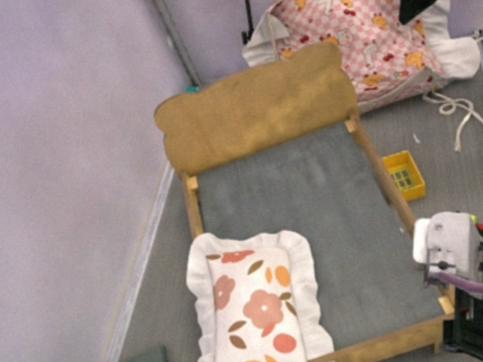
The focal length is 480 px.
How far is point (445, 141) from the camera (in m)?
0.981
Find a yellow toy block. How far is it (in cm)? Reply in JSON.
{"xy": [398, 162], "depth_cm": 96.8}
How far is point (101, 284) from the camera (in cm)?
89.9
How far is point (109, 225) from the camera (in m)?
0.936
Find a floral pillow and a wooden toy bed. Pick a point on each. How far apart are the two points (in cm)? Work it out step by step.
Floral pillow: pixel (255, 334), depth ≈ 67.9 cm
Wooden toy bed: pixel (259, 159), depth ≈ 96.8 cm
Difference across the image ≈ 29.4 cm
Depth difference = 96.8 - 67.9 = 28.9 cm
Total distance = √(difference across the image² + depth difference²) = √(29.4² + 28.9²) = 41.2 cm
